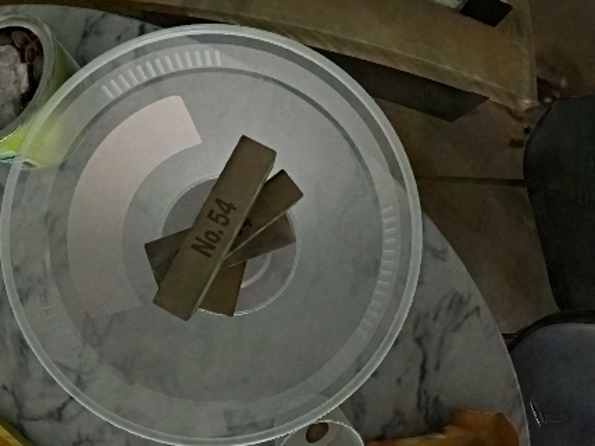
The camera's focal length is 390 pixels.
Prompt: Could you check if the spot at (428,388) is closer to the camera than 40 centimetres?
Response: yes

Prompt: Need the closer of the wooden block seen at (218,213) and the spot at (21,345) to the camera.
Response: wooden block seen at (218,213)

Prompt: Please report the distance between the lens and the spot at (20,122). In centimetres, please. A rough figure will do. Leave out the unit.
Response: 16

Prompt: Is the spot at (416,389) farther from the camera than the spot at (248,172)?
Response: yes

Prompt: Distance from camera to the spot at (217,220): does it exceed 8 centimetres?
Response: yes

Prompt: Where along the depth axis is the spot at (32,111), counting from the camera? In centimetres, please. A rough figure will do. Leave out the unit.
Response: 16

